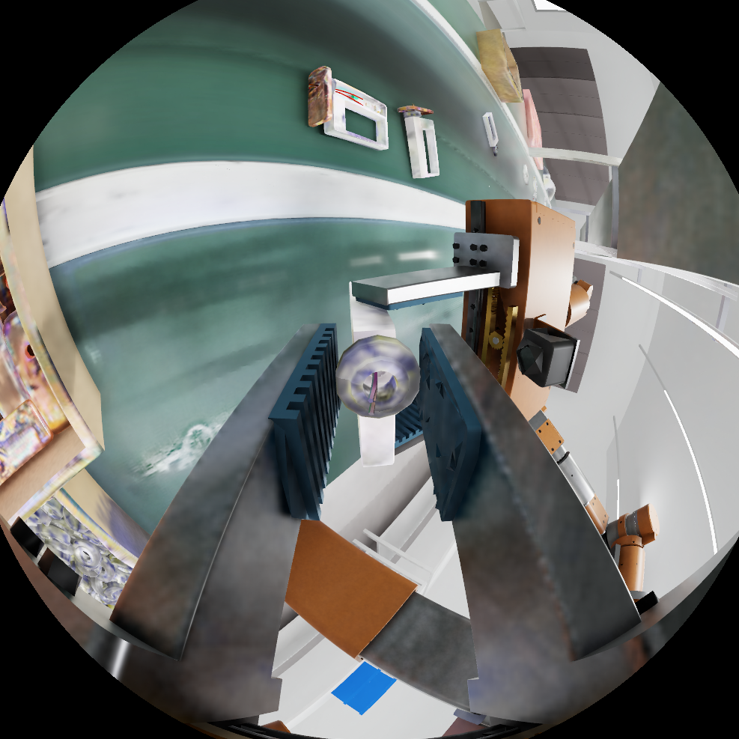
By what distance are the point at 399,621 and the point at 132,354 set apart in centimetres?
40.0

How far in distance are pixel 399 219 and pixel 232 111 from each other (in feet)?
0.716

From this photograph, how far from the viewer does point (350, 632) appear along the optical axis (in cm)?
23.7

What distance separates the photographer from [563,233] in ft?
0.444

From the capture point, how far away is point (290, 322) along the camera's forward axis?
0.721 feet

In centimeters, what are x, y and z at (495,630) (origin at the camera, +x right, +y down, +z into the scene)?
(1.4, 3.0, 1.9)

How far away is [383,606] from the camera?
0.888ft

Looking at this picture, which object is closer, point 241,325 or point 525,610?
point 525,610

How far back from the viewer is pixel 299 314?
22.5cm

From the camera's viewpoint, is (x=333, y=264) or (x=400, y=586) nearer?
(x=333, y=264)

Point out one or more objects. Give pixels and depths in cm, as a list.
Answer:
- thick ring [376,352]: 6.6 cm
- brown strip [323,102]: 15.0 cm

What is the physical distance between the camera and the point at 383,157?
0.250 m

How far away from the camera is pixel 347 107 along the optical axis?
18.2cm

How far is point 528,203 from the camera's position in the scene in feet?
0.347

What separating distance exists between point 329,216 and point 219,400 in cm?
17.6

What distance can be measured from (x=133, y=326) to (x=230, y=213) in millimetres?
96

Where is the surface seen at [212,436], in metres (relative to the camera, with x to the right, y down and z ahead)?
(-0.120, 0.052, 0.186)

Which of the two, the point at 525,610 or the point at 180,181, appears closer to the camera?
the point at 525,610
